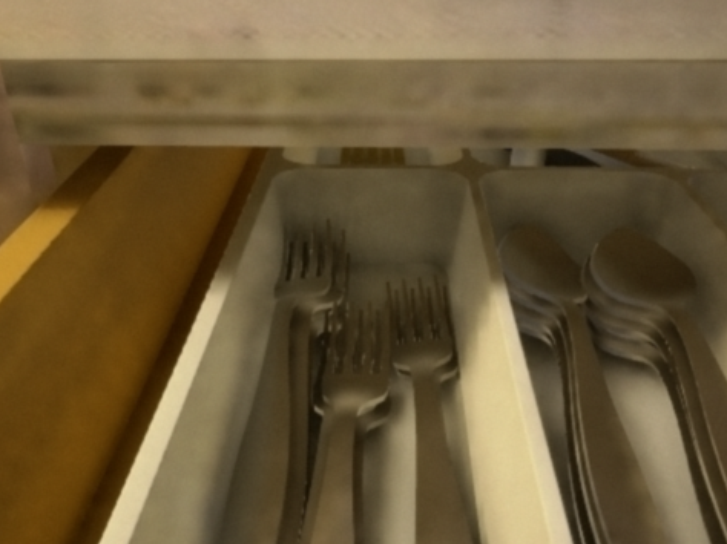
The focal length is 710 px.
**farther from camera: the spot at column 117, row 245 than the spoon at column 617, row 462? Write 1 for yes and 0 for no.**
1

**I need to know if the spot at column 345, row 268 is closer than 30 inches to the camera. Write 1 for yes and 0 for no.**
1

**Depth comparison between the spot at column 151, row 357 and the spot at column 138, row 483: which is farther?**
the spot at column 151, row 357

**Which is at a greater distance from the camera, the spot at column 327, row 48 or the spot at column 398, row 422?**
the spot at column 398, row 422

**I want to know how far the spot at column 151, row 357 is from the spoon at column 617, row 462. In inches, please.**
7.0 inches

